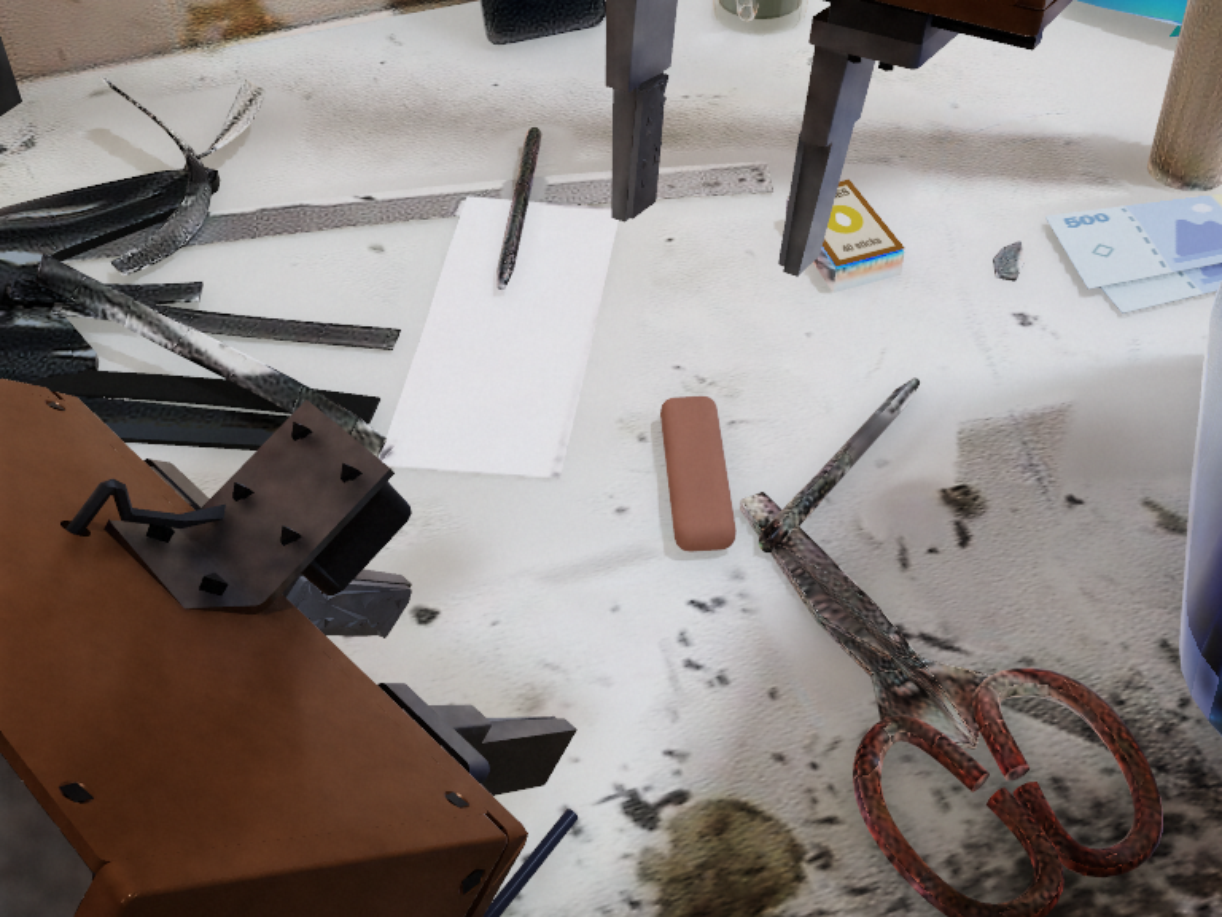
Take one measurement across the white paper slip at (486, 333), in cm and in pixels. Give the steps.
True span: about 8.0 cm
Edges: (426, 319), (588, 357)
Span in pixels = sqrt((588 - 426)^2 + (357 - 319)^2) = 166 px
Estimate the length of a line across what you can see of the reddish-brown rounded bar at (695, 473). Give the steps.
True span: about 2.4 cm
Edges: (666, 477), (726, 469)
Span in pixels = sqrt((726 - 666)^2 + (477 - 469)^2) = 61 px
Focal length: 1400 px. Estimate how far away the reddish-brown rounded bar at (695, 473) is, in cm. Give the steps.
Depth = focal length * true span / span in pixels = 1400 * 2.4 / 61 = 55.1 cm
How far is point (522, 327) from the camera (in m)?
0.64
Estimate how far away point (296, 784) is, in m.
0.21
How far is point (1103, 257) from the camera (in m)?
0.66
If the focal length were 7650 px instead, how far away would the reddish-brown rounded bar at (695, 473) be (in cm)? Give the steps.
Depth = focal length * true span / span in pixels = 7650 * 2.4 / 61 = 301.0 cm
